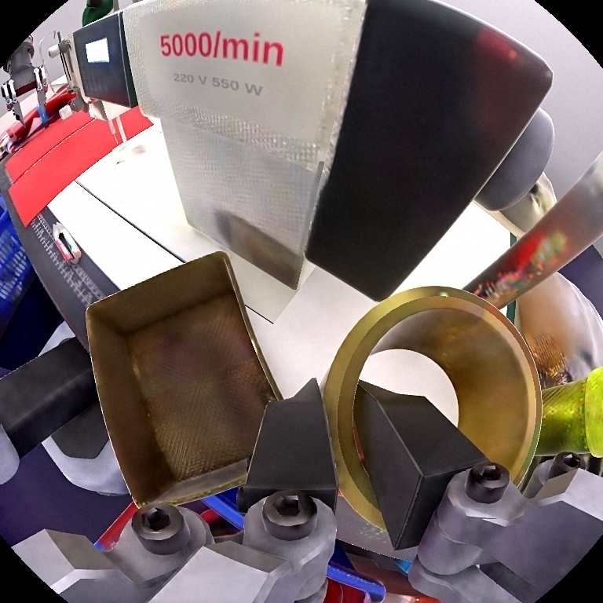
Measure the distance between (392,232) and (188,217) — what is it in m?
0.20

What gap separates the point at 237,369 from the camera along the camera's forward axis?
0.652 ft

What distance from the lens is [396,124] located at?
0.08m

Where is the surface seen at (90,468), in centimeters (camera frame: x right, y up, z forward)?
(-52.4, -41.5, 40.7)

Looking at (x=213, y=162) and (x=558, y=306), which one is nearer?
(x=213, y=162)

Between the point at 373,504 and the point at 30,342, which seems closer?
the point at 373,504

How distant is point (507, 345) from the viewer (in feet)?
0.22

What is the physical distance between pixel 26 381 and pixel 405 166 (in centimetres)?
69.9

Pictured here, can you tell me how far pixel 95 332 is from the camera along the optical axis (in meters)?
0.15

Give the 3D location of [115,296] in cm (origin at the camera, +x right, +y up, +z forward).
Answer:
(-13.2, 0.4, 15.5)

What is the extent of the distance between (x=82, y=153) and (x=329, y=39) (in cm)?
50.5

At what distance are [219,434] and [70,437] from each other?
2.097ft

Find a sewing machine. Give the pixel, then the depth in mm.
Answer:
(337, 104), 87 mm

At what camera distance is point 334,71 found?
0.07 meters

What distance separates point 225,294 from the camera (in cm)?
22.6

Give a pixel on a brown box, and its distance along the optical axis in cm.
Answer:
(186,405), 18.0 cm

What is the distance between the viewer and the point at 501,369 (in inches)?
2.88

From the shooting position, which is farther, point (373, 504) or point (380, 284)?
point (380, 284)

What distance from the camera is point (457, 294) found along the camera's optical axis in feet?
0.24
